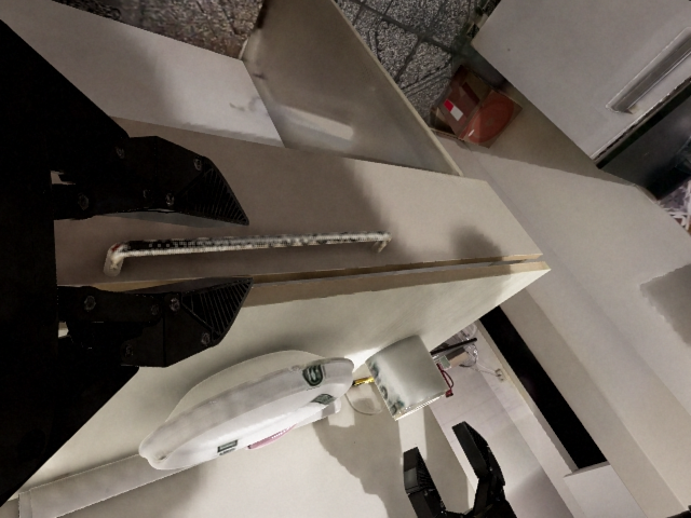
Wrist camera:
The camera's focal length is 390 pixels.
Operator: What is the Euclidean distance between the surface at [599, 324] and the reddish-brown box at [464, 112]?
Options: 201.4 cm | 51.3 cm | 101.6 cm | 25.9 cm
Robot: 101.6 cm
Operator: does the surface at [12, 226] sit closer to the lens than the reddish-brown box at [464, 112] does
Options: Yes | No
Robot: Yes
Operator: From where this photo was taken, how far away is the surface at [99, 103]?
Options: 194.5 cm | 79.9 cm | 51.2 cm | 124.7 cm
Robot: 79.9 cm
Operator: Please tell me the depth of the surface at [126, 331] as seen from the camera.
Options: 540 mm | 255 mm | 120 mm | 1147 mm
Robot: 120 mm
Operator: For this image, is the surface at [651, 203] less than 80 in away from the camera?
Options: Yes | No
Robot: Yes
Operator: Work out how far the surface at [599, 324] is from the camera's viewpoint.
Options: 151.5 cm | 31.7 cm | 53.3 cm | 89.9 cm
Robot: 151.5 cm
